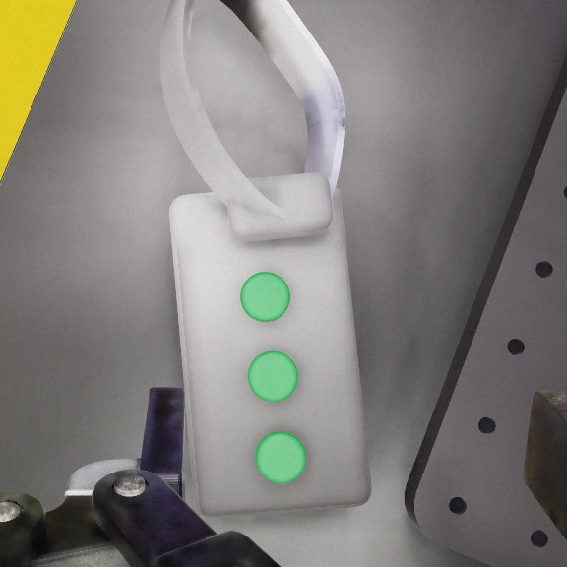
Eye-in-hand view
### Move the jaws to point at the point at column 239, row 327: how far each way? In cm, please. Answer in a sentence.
Jog 2.2 centimetres left and 0.2 centimetres up.

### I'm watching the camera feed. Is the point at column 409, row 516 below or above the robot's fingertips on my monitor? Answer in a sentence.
The point at column 409, row 516 appears below the robot's fingertips in the image.

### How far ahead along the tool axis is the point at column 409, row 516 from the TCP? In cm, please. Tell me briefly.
5.7 centimetres more.

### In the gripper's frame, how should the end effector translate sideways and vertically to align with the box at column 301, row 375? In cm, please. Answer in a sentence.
It's 0.5 centimetres left and 1.0 centimetres down.

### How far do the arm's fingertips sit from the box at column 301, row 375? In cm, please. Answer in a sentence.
The fingertips are 4.5 centimetres from the box.

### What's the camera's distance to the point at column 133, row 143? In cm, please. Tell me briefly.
About 25.7 centimetres.

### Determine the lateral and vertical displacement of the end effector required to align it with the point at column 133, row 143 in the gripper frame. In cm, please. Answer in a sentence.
I'd say 5.5 centimetres left and 4.6 centimetres up.

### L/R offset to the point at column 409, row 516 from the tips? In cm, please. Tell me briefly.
3.3 centimetres right, approximately.

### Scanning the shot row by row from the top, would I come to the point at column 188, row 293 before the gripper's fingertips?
Yes.

